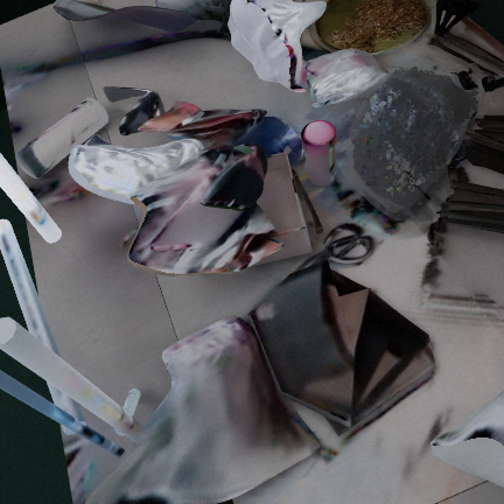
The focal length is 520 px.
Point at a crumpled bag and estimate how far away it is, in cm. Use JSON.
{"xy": [247, 441], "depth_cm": 98.4}
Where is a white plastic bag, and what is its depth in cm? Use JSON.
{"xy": [350, 74], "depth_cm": 139.6}
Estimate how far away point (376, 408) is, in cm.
99.3
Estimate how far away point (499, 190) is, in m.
1.106
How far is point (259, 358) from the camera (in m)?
1.079
